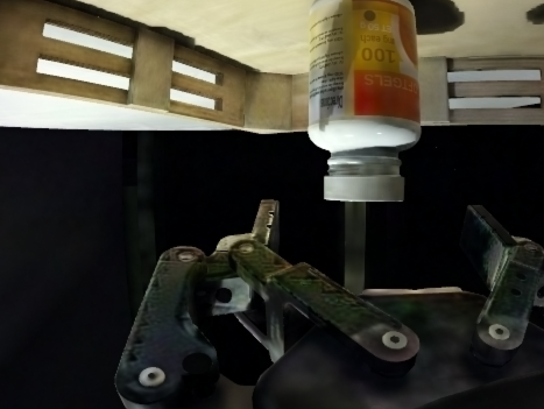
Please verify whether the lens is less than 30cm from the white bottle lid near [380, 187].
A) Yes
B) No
A
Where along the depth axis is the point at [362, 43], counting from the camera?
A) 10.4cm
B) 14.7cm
B
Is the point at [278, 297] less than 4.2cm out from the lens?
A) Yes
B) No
B
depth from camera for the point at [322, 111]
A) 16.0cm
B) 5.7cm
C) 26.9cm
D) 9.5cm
A
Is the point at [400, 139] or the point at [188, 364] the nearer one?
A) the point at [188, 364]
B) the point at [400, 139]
A
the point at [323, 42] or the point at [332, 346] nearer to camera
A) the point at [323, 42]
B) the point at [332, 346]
B
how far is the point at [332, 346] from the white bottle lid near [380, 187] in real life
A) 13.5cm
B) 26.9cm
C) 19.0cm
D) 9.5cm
D
